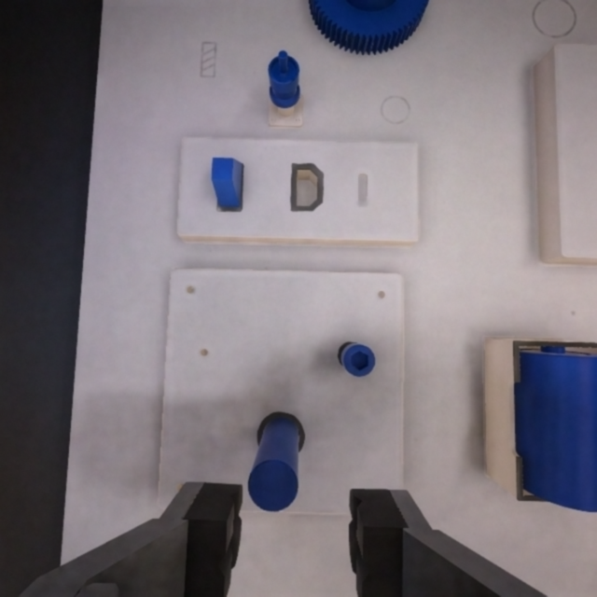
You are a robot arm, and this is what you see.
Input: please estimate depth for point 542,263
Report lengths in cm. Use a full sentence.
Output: Looking through the camera, point 542,263 is about 14.9 centimeters away.
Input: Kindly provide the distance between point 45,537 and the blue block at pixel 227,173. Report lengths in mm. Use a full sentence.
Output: In the real scene, point 45,537 and the blue block at pixel 227,173 are separated by 199 millimeters, point to point.
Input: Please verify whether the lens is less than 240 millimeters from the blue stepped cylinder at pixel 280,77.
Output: yes
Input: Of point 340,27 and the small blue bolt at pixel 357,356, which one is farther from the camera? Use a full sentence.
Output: Ranking the small blue bolt at pixel 357,356 and point 340,27 by depth, the farther comes out as point 340,27.
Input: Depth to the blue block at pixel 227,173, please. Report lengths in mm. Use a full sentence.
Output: From the lens, the blue block at pixel 227,173 is about 127 millimeters away.
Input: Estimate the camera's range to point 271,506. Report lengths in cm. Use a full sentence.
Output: The estimated depth of point 271,506 from the camera is 9.4 centimeters.
